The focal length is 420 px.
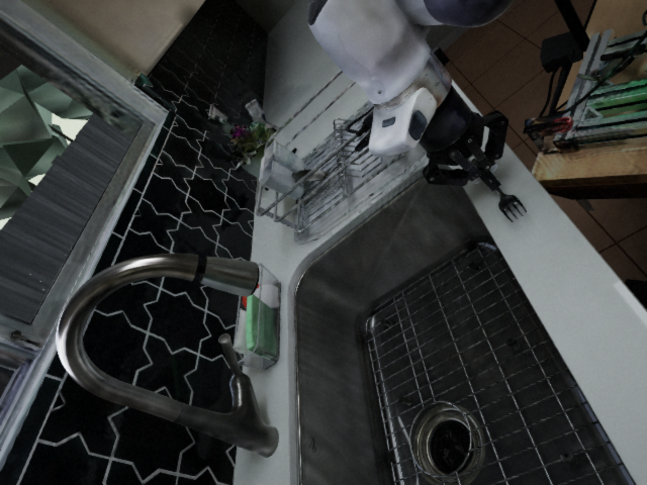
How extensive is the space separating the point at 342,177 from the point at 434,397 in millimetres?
478

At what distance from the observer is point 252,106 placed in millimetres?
1412

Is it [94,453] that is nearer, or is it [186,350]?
[94,453]

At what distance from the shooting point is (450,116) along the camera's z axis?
49.8 centimetres

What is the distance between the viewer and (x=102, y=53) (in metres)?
1.146

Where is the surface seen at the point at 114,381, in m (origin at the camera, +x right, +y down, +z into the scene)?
(-0.273, 0.182, 0.545)

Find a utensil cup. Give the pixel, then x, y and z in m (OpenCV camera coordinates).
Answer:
[275, 165], at (-0.112, -0.180, 0.968)

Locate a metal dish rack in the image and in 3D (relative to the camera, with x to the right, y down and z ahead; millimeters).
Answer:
(306, 176), at (-32, -128, 804)

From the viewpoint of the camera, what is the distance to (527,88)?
2.035 m

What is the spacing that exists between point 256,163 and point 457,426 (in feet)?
2.751

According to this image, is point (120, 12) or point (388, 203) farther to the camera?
point (120, 12)

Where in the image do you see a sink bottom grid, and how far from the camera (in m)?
[474, 266], 0.846 m

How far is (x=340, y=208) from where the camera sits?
2.963 feet

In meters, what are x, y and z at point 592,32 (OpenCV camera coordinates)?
(0.596, -0.464, 0.920)

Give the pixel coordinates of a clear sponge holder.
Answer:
(271, 313)

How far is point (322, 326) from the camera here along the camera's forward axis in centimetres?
89.4

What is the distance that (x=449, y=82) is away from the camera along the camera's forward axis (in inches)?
18.95

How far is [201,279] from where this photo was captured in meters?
0.510

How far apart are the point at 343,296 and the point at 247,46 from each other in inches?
67.40

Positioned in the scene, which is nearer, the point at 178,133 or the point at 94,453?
the point at 94,453

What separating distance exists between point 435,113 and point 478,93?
2044 mm
